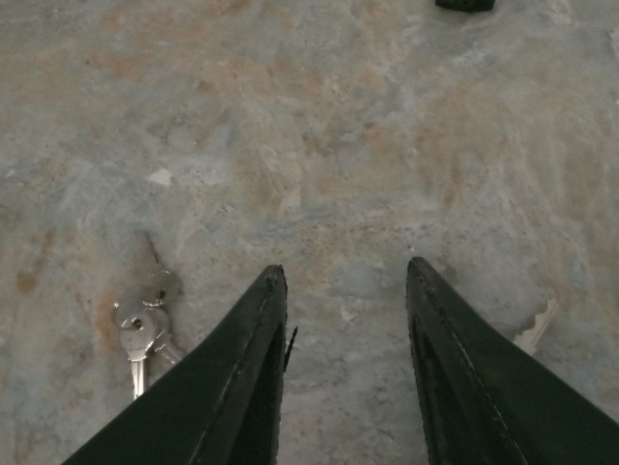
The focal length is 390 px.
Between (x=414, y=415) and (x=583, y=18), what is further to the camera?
(x=583, y=18)

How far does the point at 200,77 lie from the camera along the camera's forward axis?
0.22 meters

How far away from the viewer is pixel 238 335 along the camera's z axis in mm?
70

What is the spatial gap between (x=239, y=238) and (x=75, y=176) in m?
0.09

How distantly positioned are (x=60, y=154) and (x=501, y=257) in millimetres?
221

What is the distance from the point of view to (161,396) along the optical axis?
2.26 inches

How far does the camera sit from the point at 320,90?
0.20 m

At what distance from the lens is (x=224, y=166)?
19.8 cm

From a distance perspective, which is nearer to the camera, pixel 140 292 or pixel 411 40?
pixel 140 292

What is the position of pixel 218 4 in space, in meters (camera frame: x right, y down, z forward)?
(-0.053, -0.137, 0.235)

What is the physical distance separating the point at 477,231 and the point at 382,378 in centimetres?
7.4

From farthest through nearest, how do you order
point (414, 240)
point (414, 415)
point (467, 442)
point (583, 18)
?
point (583, 18) > point (414, 240) > point (414, 415) > point (467, 442)

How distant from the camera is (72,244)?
19.7cm

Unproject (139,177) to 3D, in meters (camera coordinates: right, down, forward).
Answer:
(-0.082, -0.028, 0.203)

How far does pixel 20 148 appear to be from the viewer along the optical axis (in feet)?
0.72

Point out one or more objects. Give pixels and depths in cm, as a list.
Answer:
- keys (148, 337): 17.2 cm

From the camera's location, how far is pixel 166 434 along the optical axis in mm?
51

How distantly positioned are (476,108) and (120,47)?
202 mm
